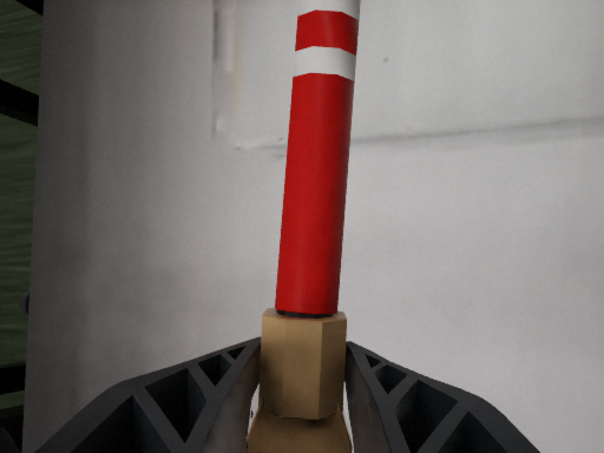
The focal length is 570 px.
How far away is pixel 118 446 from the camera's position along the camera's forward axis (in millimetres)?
74

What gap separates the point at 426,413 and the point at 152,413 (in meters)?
0.041

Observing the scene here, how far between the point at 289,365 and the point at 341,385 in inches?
0.45

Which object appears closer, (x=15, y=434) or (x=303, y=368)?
(x=303, y=368)

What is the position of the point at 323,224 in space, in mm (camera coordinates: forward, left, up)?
(105, -4, 0)

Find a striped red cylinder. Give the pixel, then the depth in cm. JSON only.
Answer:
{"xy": [314, 270], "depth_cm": 10.5}

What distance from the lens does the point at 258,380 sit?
0.354 feet

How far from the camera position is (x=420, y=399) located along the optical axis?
3.50 inches

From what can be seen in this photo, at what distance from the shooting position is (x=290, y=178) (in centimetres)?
10.8

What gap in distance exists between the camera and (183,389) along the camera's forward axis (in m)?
0.090

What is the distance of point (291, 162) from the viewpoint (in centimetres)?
10.8

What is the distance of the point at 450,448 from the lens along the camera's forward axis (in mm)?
71

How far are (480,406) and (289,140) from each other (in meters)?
0.059

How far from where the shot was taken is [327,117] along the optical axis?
4.18 inches

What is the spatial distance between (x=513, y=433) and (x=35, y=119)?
0.672 meters

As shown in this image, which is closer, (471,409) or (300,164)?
(471,409)

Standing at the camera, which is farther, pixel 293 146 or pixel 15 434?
pixel 15 434

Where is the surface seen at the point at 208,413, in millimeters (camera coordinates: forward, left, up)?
(72, 12, -24)
